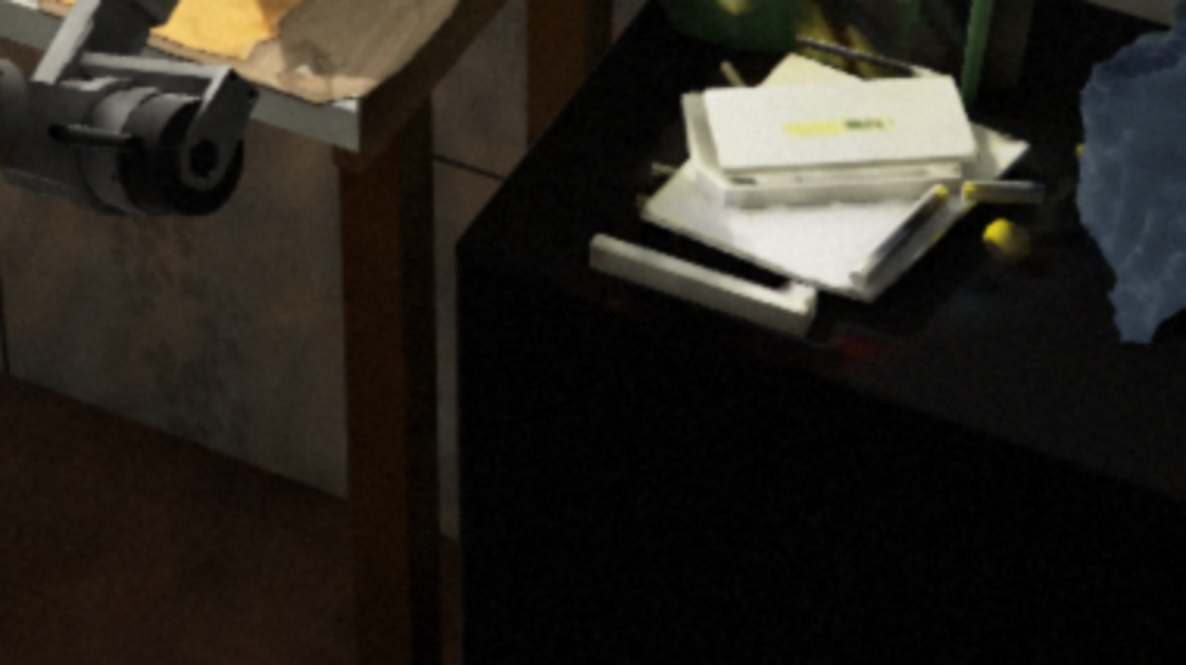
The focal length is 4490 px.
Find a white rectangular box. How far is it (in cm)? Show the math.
Pixel: (903, 117)
Edge pixels: (712, 133), (966, 118)
Apparent size = sqrt((966 - 712)**2 + (133 - 118)**2) = 254 px
Actual size ~ 15.4 cm
Distance from the camera = focal length * actual size / apparent size = 4490 * 15.4 / 254 = 272.2 cm
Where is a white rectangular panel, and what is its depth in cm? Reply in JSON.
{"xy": [816, 245], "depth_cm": 265.4}
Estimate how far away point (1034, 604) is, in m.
2.616
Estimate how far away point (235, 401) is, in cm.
352.1
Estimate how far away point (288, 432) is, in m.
3.509
